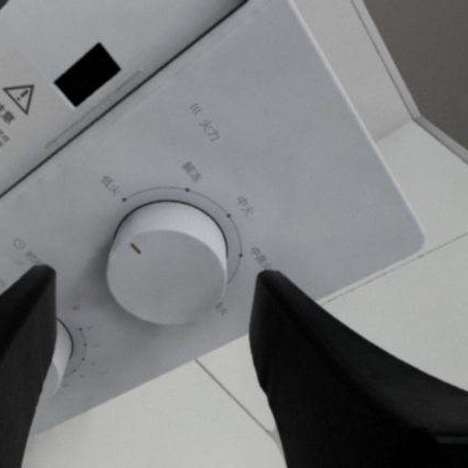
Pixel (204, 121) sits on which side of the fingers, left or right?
right
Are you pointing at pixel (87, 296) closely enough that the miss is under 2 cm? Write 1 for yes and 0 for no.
0
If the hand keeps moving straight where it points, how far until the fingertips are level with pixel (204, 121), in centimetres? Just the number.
2.6
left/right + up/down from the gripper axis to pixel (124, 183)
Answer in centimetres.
left 1.0 / up 2.2
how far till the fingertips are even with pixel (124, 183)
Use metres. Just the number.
0.031
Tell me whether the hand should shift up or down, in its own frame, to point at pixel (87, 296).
down
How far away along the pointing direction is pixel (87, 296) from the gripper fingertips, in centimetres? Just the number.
3.7
